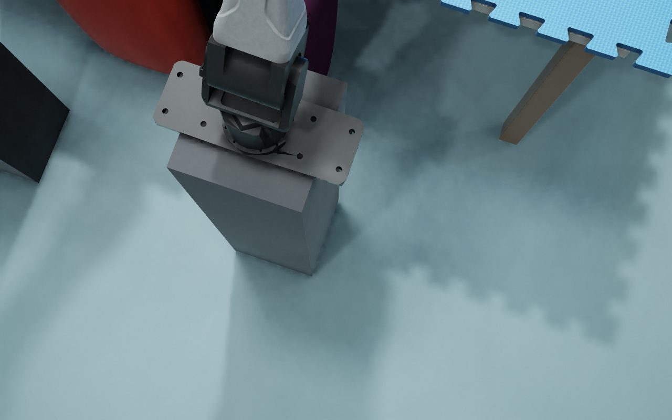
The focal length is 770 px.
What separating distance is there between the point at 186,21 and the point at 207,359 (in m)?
0.549

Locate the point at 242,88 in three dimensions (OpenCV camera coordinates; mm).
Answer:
(-78, -101, 643)

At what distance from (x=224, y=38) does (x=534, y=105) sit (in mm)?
692

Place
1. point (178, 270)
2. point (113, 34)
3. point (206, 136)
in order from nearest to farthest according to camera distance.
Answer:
point (206, 136), point (113, 34), point (178, 270)

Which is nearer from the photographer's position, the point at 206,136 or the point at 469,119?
the point at 206,136

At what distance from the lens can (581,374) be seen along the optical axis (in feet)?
4.286

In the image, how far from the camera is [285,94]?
2.155ft

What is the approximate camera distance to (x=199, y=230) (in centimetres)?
133.4

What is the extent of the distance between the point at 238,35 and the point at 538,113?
0.719 metres

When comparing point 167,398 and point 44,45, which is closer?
point 167,398

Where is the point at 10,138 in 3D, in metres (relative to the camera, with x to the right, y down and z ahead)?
(-0.501, -0.109, 1.190)

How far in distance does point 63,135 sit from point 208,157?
2.298 ft

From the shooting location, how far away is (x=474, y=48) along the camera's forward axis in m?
1.410

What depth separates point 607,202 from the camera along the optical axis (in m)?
1.363

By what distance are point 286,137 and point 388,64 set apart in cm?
68.6

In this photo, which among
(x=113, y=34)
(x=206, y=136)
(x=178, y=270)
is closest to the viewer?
(x=206, y=136)

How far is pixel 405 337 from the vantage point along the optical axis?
1.310m

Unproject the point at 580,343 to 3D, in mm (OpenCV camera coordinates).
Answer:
(416, 227, 1316)

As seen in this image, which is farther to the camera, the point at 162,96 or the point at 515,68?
the point at 515,68

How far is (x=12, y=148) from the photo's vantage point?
1.208 meters

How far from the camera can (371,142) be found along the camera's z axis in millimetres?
1372

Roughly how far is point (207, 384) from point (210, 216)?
40.2 centimetres

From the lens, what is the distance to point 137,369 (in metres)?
1.288
